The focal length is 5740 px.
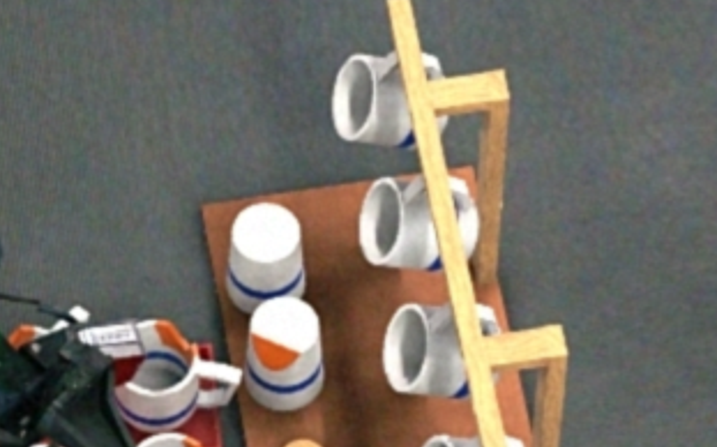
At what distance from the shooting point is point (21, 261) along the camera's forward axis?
150.86 inches

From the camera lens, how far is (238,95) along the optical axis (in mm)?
3901

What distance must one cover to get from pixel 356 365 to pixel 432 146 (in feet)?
0.780

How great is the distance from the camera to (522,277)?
383.2 centimetres

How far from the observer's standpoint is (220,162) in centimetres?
387.4

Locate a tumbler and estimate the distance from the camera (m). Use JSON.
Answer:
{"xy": [284, 351], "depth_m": 3.717}

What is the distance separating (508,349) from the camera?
352.7 cm

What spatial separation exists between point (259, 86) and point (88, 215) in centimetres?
15.4

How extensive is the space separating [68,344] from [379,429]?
14.13 inches

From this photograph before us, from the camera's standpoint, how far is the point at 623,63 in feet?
12.861

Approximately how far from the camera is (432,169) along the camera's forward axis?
3592 millimetres

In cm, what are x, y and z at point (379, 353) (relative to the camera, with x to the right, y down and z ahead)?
(1.4, 8.6, 379.0)

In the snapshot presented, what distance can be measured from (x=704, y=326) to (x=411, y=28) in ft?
1.060

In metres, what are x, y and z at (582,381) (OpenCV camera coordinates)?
(0.148, 0.104, 3.793)

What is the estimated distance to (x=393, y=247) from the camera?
363.9 cm
